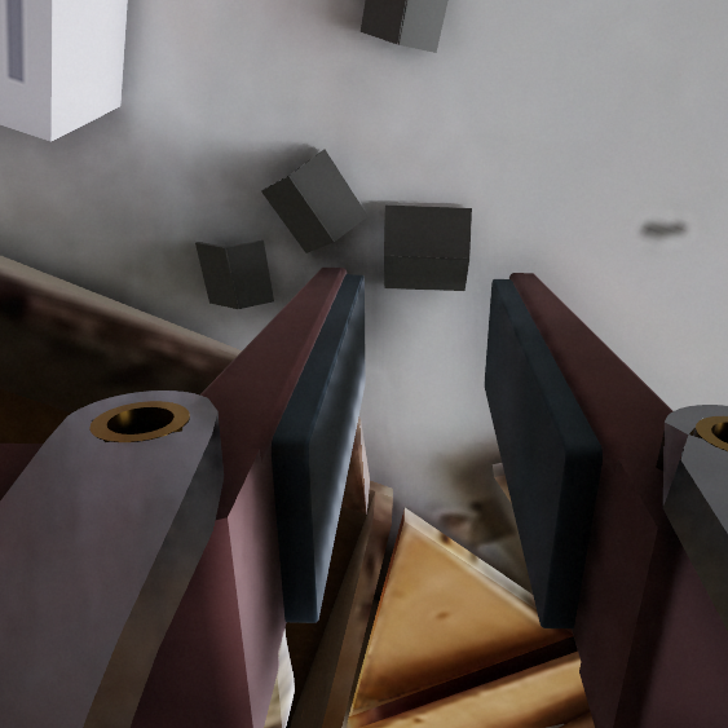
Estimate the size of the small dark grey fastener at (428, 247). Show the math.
Actual size ~ 1.4 cm
Opposite edges: (384, 246), (470, 249)
Size in the image = sqrt((470 - 384)**2 + (249 - 246)**2) = 86 px
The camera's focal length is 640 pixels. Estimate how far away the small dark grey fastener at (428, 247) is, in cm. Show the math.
Depth = focal length * actual size / size in the image = 640 * 1.4 / 86 = 10.4 cm
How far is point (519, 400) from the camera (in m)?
0.08
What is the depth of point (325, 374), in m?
0.07
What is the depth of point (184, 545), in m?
0.03
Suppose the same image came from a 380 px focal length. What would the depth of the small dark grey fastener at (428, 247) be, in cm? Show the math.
Depth = focal length * actual size / size in the image = 380 * 1.4 / 86 = 6.2 cm
